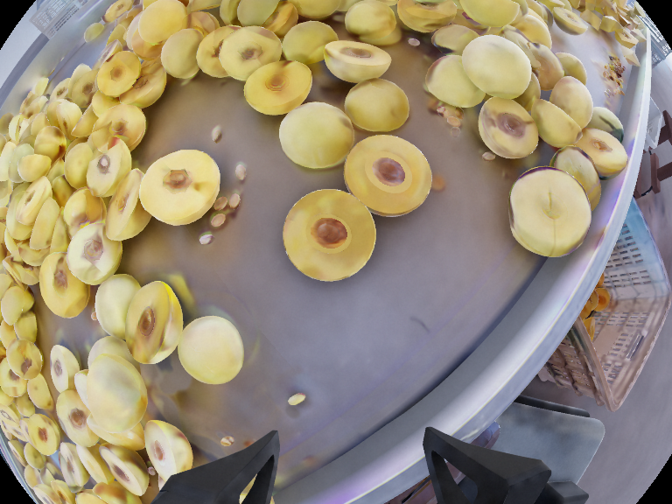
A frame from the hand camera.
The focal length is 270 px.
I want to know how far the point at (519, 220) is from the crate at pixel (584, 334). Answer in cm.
~31 cm
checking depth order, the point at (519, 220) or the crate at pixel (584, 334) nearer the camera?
the point at (519, 220)
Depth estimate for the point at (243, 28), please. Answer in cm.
~21 cm
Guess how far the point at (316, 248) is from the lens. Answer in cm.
~18 cm
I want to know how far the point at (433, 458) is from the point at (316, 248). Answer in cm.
~15 cm
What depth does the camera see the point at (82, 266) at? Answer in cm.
~18 cm
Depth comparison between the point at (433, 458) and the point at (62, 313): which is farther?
the point at (62, 313)
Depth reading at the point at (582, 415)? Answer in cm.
~40 cm
